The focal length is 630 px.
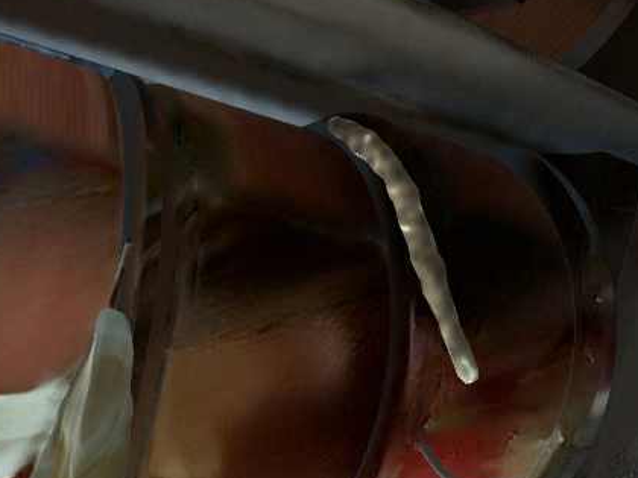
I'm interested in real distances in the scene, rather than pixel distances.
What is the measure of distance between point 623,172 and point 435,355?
6.25 inches

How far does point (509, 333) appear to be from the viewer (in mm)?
262

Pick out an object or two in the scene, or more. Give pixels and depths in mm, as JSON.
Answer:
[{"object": "jagged tapering shard", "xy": [96, 451], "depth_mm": 145}]

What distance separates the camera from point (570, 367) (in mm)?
282

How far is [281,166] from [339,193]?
2.6 centimetres

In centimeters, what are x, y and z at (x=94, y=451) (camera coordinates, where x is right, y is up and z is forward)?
(-5.1, -4.9, 14.5)

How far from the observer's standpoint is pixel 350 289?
236mm

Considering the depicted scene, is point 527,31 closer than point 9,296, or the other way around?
point 9,296

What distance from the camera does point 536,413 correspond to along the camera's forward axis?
275mm

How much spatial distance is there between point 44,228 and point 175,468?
86 mm

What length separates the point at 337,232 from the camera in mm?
242

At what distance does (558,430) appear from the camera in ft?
0.96

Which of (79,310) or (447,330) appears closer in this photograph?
(79,310)

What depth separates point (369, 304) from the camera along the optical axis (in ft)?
0.78

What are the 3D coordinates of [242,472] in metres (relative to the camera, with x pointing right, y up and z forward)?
(-0.027, -0.082, 0.217)

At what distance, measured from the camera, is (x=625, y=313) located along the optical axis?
330 millimetres

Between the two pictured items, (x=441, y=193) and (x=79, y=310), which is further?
(x=441, y=193)

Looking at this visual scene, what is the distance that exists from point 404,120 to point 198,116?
0.14 meters
